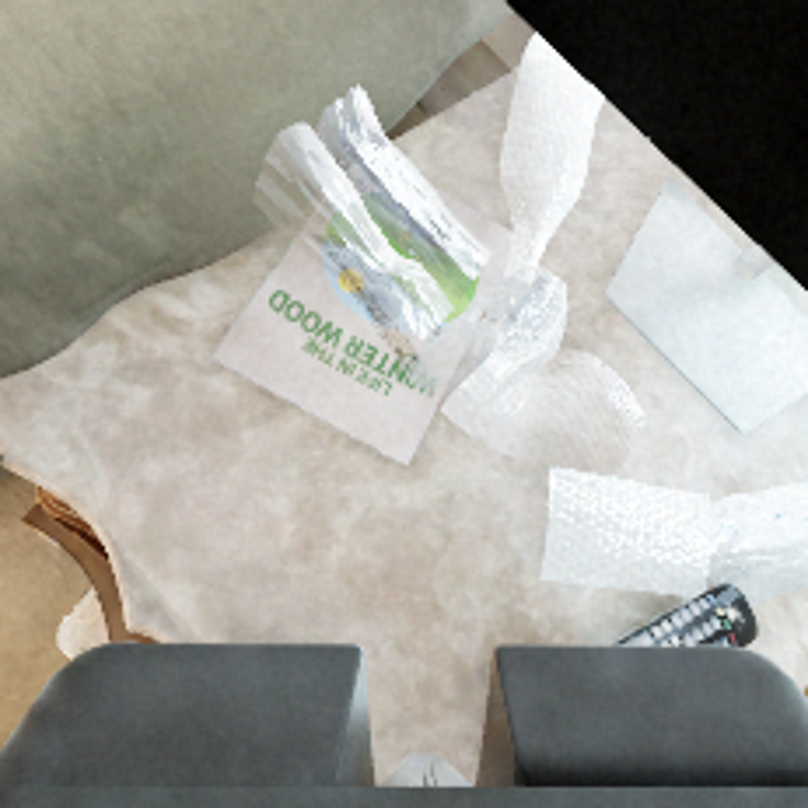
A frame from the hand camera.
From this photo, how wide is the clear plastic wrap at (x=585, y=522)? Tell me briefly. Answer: Somewhere near 0.076 m.
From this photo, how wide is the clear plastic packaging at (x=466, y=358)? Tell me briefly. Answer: Somewhere near 0.064 m.
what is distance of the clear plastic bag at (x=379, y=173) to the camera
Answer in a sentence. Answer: It's about 0.487 m away.
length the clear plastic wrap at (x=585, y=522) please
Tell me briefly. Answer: Maybe 0.117 m.
